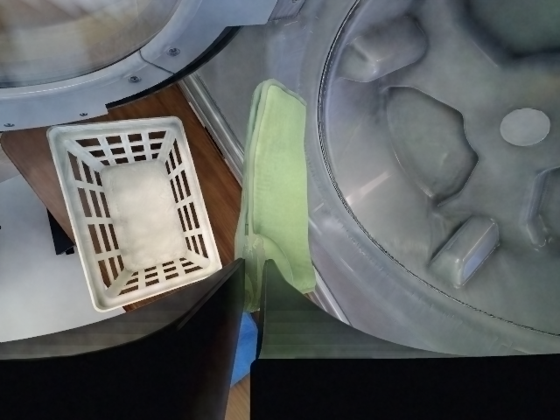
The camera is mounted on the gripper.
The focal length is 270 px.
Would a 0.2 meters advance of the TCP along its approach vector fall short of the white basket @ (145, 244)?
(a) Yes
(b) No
(b)
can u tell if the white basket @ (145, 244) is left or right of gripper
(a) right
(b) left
(b)
